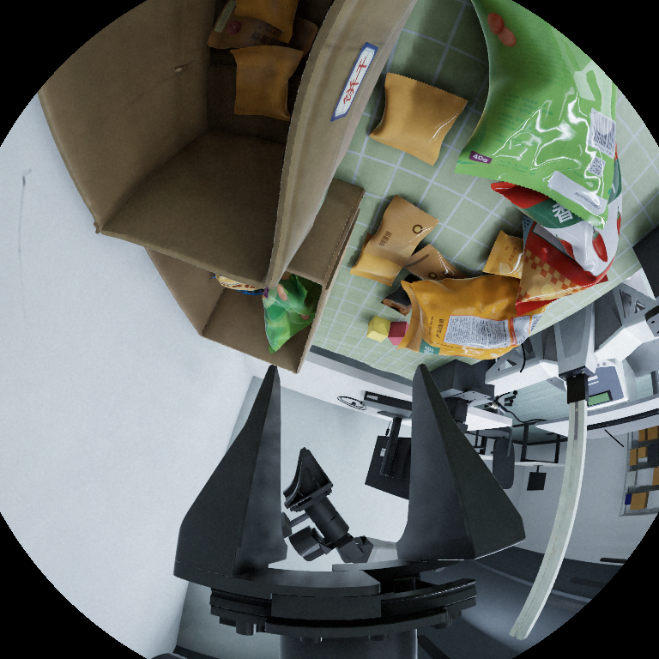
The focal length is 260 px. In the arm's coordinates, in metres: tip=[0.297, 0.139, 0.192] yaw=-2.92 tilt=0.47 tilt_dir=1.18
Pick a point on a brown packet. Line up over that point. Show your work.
Brown packet: pixel (417, 224)
Spot straight below the gripper: (401, 147)
Offset right in the picture ≈ 0.035 m
Offset up in the picture ≈ -0.084 m
Picture right, in the arm's axes = (cos(yaw), sin(yaw)) = (cos(-2.92), sin(-2.92)) = (-0.976, -0.220)
Picture up, in the arm's axes = (-sin(yaw), cos(yaw)) = (0.220, -0.976)
Move = offset right × picture right + offset up × picture up = 0.035 × (-0.976, -0.220) + (-0.084) × (0.220, -0.976) = (-0.053, 0.074) m
Target = tip + move = (0.297, 0.139) + (-0.053, 0.074) = (0.244, 0.213) m
Distance to move = √((-0.053)² + 0.074²) = 0.091 m
Lined up already (within 0.02 m)? 0.091 ≥ 0.02, so no
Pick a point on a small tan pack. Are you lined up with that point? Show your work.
Small tan pack: pixel (408, 101)
Spot straight below the gripper: (401, 147)
Offset right in the picture ≈ 0.000 m
Offset up in the picture ≈ 0.053 m
Picture right, in the arm's axes = (cos(yaw), sin(yaw)) = (cos(-2.92), sin(-2.92)) = (-0.976, -0.220)
Picture up, in the arm's axes = (-sin(yaw), cos(yaw)) = (0.220, -0.976)
Move = offset right × picture right + offset up × picture up = 0.000 × (-0.976, -0.220) + 0.053 × (0.220, -0.976) = (0.012, -0.052) m
Target = tip + move = (0.297, 0.139) + (0.012, -0.052) = (0.309, 0.087) m
Distance to move = √(0.012² + (-0.052)²) = 0.053 m
Lined up (within 0.02 m)? 0.053 ≥ 0.02, so no
